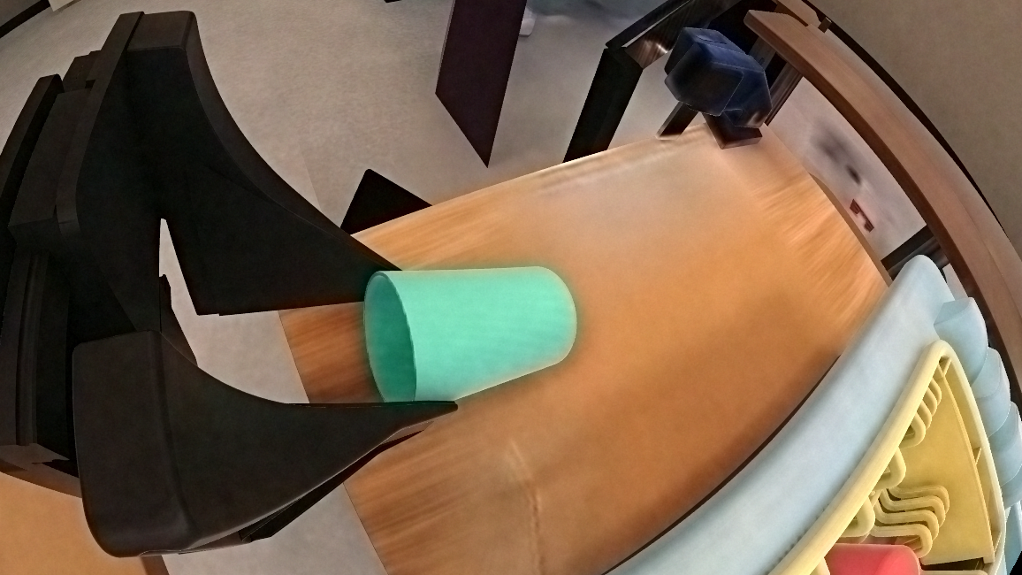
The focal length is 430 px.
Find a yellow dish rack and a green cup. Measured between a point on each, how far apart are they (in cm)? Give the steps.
Yellow dish rack: pixel (916, 431), depth ≈ 8.0 cm
Green cup: pixel (515, 323), depth ≈ 13.8 cm
Offset across the image ≈ 14.2 cm
Depth offset = 13.8 − 8.0 = 5.8 cm
Total distance = √(offset across the image² + depth offset²) = √(14.2² + 5.8²) = 15.3 cm
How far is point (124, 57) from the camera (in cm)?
5.4
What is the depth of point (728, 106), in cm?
23.0
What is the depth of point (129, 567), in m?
0.133
